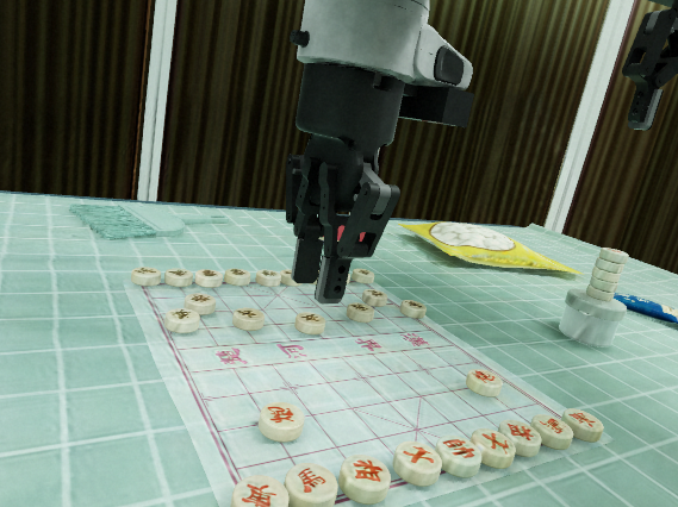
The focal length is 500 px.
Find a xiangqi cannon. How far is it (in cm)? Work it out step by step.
Location: (271, 420)
Opposite edges: (259, 417), (303, 426)
Apparent span = sqrt((303 - 259)^2 + (426 - 417)^2) = 45 px
True span ≈ 2.4 cm
Depth = focal length * true span / apparent span = 500 * 2.4 / 45 = 26.7 cm
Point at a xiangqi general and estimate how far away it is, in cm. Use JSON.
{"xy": [453, 452], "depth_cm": 27.5}
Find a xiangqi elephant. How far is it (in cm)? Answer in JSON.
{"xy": [530, 439], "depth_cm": 30.2}
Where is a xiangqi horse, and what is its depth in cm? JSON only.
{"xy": [543, 426], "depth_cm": 31.9}
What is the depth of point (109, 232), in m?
0.55
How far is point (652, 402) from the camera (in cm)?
41.0
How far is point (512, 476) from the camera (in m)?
0.28
